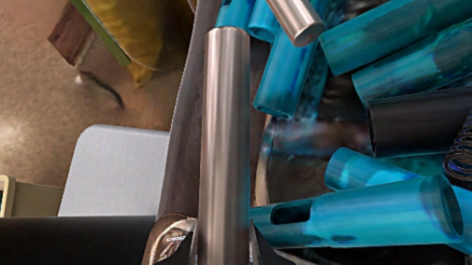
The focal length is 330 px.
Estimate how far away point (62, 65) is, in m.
1.228
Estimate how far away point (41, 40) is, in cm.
130.1
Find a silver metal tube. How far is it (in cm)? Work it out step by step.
Position in the image: (225, 163)
Opposite edges: (200, 158), (249, 158)
Span in pixels = 249 − 200 = 49 px
Actual span ≈ 2.0 cm
Depth = focal length × actual span ÷ span in pixels = 330 × 2.0 ÷ 49 = 13.5 cm
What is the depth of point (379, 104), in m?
0.181
